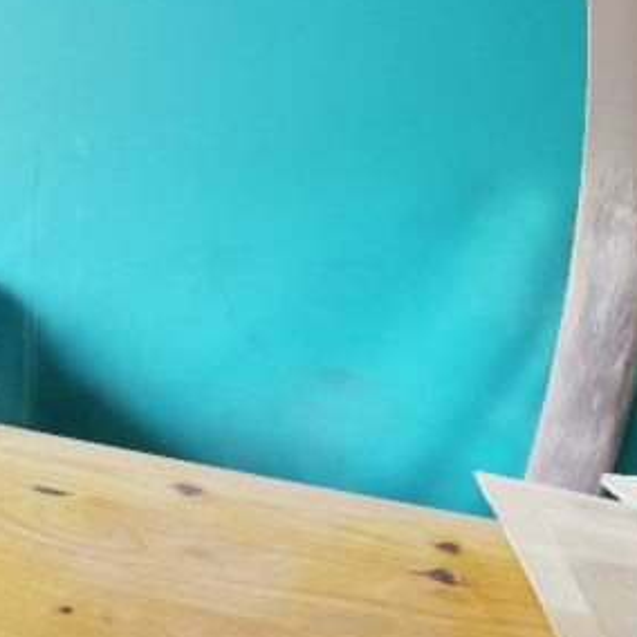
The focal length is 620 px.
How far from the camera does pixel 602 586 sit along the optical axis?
0.43 meters

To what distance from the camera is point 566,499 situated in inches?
24.45

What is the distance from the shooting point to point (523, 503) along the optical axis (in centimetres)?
58.3

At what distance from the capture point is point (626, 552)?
0.51 metres

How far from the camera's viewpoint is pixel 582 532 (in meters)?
0.53

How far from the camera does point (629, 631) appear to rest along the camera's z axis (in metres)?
0.37

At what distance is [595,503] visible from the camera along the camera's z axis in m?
0.63
